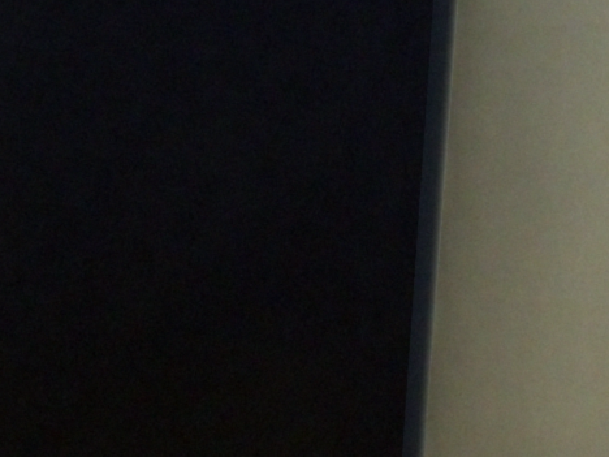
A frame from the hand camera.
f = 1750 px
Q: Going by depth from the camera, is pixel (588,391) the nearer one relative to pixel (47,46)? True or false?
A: False.
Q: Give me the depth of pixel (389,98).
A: 83 mm.
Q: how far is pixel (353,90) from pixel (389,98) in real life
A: 2 mm.
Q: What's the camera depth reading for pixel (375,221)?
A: 85 mm.
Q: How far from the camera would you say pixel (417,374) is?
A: 89 mm.
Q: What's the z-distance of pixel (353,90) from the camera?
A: 83 mm.
